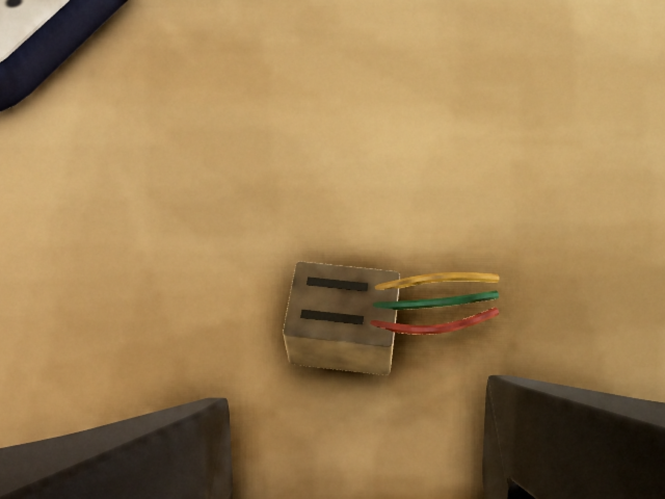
The camera sees the surface at (476, 347) at a depth of 0.106 m.
In terms of distance to the camera, between the small grey connector near (321, 308) and the surface at (379, 25) the larger belongs to the surface at (379, 25).
From the viewpoint of this photo, the surface at (317, 180) is 0.122 m away.
Between the surface at (502, 133) and the surface at (347, 347), the one closer to the camera is the surface at (347, 347).
